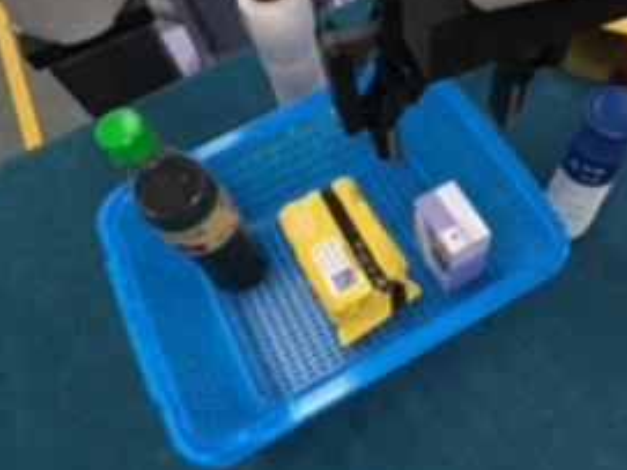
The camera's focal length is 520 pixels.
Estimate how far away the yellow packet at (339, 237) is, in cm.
51.0
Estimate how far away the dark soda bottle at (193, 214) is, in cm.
39.7
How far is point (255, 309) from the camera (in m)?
0.524
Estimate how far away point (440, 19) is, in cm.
15.8
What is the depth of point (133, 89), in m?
0.775
